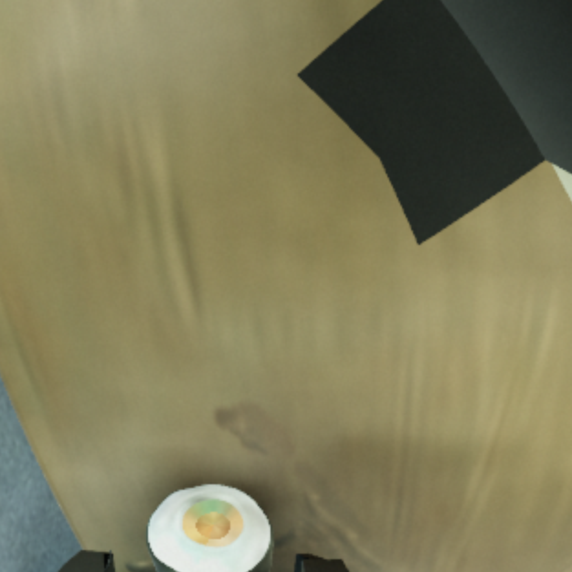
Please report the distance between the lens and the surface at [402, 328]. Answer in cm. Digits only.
11.1

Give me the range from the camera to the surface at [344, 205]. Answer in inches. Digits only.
4.0

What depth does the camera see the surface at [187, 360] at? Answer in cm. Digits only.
12.2

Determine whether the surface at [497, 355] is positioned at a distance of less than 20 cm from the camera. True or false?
True

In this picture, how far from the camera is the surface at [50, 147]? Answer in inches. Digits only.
4.0

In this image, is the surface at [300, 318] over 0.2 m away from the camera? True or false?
False

